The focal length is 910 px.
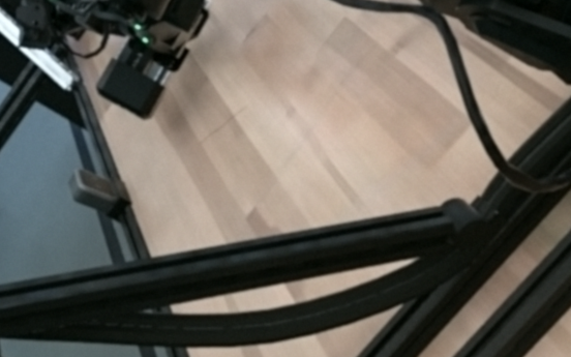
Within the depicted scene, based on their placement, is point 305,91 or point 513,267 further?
point 305,91

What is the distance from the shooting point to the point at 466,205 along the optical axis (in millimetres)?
518

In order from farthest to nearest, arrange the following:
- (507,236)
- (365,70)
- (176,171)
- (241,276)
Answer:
(176,171) → (365,70) → (507,236) → (241,276)

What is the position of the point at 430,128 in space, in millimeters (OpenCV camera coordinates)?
(99, -34, 634)

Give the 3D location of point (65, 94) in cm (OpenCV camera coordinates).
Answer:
(-64.1, -24.5, 262.9)

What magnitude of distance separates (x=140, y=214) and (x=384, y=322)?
0.382m

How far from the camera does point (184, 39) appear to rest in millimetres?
881

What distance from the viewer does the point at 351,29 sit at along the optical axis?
0.768 metres

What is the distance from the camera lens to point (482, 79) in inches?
24.39

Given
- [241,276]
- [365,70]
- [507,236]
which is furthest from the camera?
[365,70]

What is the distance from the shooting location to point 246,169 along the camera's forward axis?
788mm

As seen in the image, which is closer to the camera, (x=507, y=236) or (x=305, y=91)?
(x=507, y=236)

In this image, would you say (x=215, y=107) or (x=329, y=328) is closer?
(x=329, y=328)

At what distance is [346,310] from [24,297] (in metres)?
0.172

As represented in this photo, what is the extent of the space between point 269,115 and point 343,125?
4.28 inches

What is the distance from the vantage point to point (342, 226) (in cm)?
49.9

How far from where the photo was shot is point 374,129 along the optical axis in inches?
26.77

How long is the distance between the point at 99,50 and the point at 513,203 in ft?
1.584

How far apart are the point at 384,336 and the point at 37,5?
0.638 metres

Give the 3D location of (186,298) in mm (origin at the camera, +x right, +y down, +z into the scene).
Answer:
(-51, 62, 468)

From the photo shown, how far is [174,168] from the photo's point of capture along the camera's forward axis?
889mm

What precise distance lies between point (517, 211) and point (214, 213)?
33.6 centimetres

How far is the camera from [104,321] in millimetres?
472
